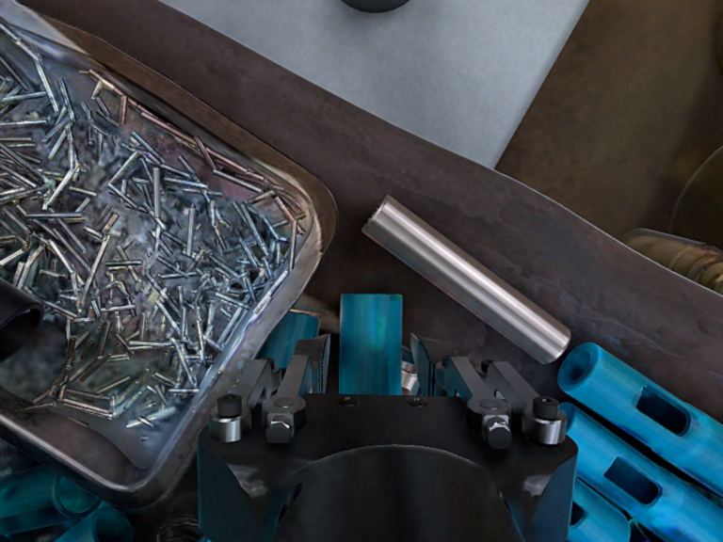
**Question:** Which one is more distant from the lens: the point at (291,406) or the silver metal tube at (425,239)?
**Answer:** That would be the silver metal tube at (425,239).

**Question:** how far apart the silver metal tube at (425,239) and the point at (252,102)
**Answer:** Around 11.1 centimeters.

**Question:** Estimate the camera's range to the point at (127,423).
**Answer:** Its depth is about 24.2 centimeters.

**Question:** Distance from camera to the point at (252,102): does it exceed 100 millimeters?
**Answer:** yes

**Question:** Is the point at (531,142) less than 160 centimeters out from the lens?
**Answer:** yes

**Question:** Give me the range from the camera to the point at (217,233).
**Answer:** I'd estimate 22.5 centimeters.

